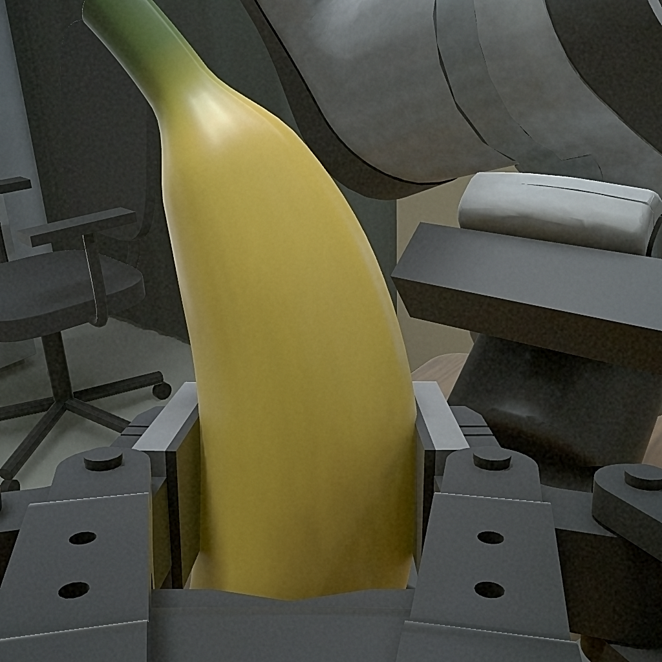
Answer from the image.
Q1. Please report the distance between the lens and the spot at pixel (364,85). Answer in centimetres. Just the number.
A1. 31.8

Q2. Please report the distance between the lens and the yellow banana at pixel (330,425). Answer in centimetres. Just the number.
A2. 10.8

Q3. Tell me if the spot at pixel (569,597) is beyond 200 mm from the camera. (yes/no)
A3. no

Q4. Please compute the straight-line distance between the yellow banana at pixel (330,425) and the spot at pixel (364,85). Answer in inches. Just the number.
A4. 9.5

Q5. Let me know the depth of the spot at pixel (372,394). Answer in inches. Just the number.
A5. 4.3

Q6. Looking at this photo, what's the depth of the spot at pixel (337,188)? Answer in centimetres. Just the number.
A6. 11.7

